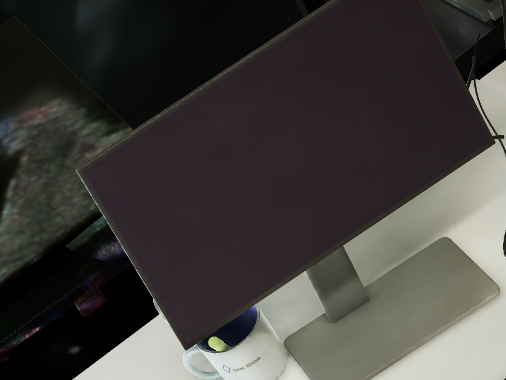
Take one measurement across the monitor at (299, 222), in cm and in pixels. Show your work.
Actual span ~ 49.6 cm
Endpoints: (162, 312), (477, 106)
Span in pixels = sqrt((477 - 162)**2 + (312 - 106)**2) = 376 px
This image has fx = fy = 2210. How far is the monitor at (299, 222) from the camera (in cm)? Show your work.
Distance from the camera = focal length * actual span / span in pixels = 2210 * 49.6 / 376 = 291.5 cm
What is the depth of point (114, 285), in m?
3.675
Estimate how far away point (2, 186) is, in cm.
370.9
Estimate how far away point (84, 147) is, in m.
3.696
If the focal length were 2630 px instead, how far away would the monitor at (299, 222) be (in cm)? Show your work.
Distance from the camera = focal length * actual span / span in pixels = 2630 * 49.6 / 376 = 346.9 cm
